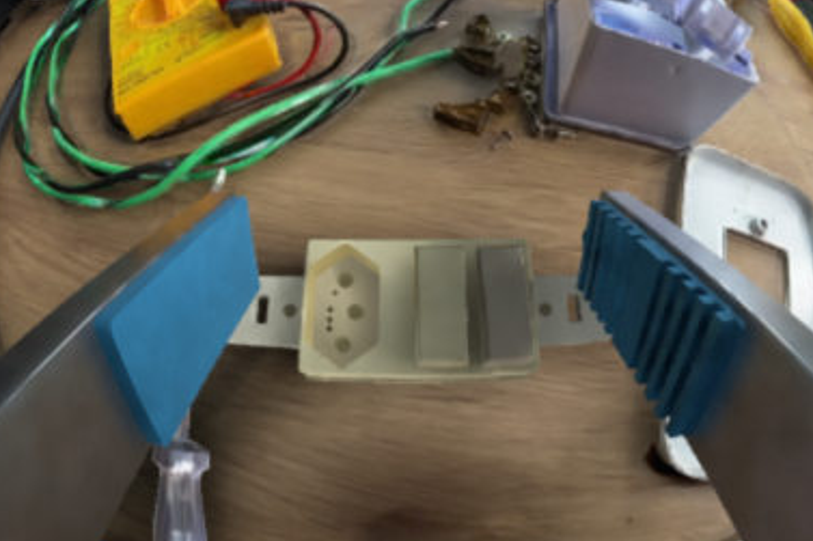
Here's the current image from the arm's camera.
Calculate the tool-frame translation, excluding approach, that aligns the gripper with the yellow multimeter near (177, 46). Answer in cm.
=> 9.5 cm left; 4.9 cm up
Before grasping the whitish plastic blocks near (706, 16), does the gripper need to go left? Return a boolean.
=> False
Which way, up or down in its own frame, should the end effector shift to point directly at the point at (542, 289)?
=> Down
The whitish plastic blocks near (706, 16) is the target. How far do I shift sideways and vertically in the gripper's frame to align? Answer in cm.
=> 9.0 cm right; 5.9 cm up
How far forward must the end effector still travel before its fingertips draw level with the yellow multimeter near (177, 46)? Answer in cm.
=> 7.9 cm
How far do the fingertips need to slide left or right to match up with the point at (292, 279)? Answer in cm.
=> 3.3 cm left
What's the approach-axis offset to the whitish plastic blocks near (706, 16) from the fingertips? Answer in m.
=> 0.037 m
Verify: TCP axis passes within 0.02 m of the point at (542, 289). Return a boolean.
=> False
